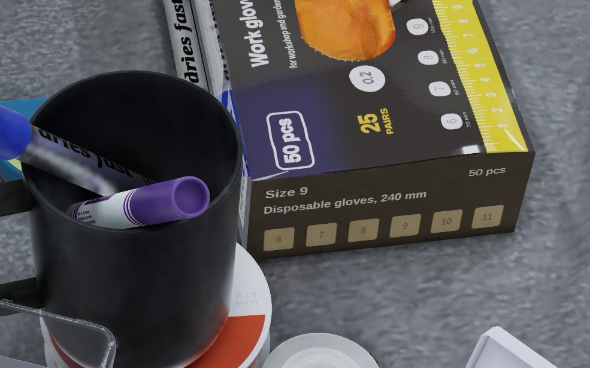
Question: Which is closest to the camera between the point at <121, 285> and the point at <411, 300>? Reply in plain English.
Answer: The point at <121, 285> is nearer.

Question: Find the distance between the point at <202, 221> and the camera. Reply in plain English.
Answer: Roughly 553 mm.

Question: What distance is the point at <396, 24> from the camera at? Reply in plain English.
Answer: I'd estimate 730 mm.

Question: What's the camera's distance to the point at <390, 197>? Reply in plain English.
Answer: I'd say 689 mm.

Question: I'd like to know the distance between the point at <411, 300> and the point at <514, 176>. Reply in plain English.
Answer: ~74 mm

